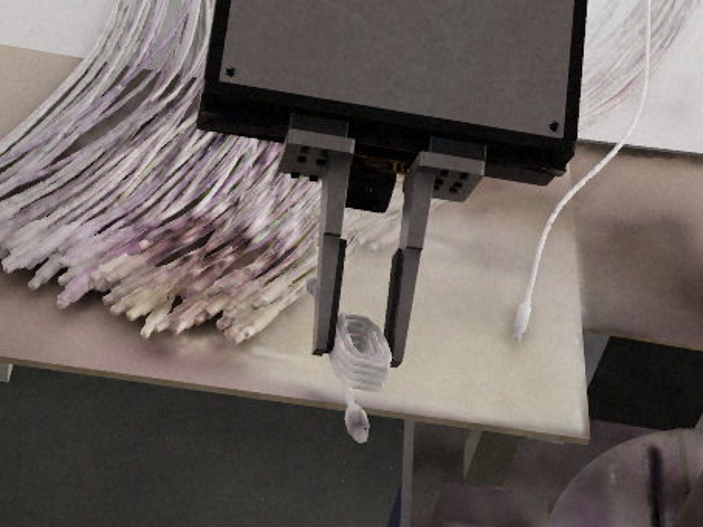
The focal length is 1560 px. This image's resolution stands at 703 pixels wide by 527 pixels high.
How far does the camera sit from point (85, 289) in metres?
0.82

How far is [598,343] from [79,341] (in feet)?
1.03

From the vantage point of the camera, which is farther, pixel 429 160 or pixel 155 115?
pixel 155 115

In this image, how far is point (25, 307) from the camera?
32.19 inches

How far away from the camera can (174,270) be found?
0.85 meters

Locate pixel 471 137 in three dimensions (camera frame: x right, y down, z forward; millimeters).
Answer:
(48, -51, 626)

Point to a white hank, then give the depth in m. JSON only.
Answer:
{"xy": [350, 368], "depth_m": 0.578}

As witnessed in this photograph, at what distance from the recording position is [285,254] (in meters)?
0.88

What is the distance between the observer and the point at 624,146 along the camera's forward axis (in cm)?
100.8

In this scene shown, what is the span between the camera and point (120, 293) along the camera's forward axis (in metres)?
0.82

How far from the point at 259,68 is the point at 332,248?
7.7 cm

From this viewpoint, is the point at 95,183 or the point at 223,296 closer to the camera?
the point at 223,296

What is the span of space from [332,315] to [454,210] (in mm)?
330

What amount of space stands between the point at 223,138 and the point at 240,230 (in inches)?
2.95

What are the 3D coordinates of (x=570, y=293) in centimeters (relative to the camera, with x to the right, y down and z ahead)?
(12.6, 1.7, 89.9)

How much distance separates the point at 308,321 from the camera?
0.85m

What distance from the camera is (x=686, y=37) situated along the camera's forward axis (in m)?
1.10

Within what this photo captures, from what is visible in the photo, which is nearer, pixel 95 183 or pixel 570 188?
pixel 95 183
